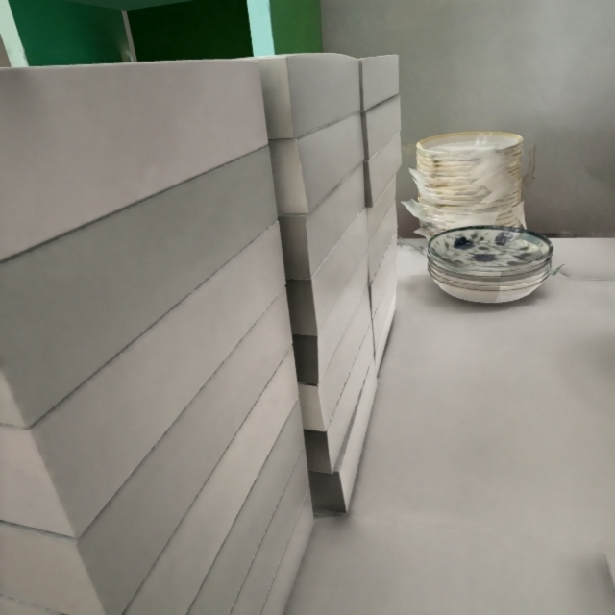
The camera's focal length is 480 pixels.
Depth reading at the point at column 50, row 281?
13.2 cm

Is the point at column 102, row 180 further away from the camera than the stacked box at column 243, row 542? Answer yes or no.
No

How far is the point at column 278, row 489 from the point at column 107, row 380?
19.1 cm

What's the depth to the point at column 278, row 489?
31.5 cm

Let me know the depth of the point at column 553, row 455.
44.7 cm

